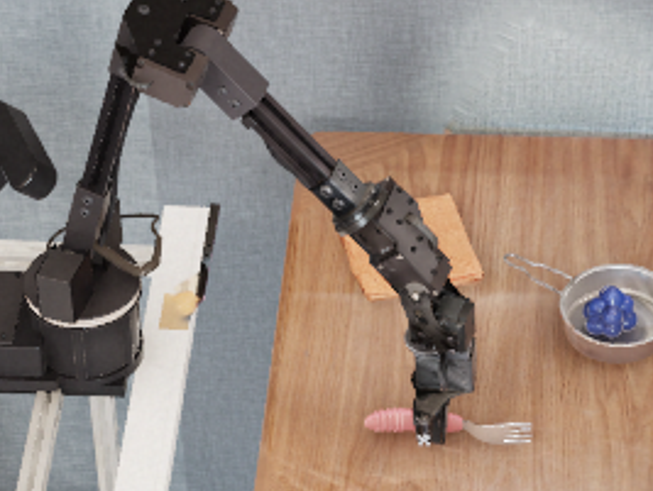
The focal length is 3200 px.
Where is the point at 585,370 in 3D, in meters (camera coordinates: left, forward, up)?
(-0.216, 2.666, -0.104)

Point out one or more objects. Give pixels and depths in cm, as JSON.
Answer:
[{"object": "blue grapes", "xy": [615, 311], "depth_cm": 267.2}, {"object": "fork", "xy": [502, 436], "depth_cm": 259.7}]

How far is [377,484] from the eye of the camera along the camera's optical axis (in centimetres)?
257.9

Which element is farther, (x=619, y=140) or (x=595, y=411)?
(x=619, y=140)

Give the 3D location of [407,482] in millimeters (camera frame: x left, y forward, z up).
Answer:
(-65, 2580, -191)

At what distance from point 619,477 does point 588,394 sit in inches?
3.81

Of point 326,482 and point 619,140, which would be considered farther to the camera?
point 619,140

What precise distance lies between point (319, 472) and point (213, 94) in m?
0.349

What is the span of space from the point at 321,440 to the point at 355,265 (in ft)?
0.668

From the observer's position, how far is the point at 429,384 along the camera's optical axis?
8.406ft

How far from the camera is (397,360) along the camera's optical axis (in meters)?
2.683

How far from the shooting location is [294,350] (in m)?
2.696

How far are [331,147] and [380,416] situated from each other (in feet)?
1.185

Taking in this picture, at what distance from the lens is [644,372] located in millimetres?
2661

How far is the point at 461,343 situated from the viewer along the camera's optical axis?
8.248 feet

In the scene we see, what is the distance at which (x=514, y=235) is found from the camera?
9.152 ft

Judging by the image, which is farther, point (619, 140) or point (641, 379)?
point (619, 140)

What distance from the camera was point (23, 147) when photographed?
2.311 m
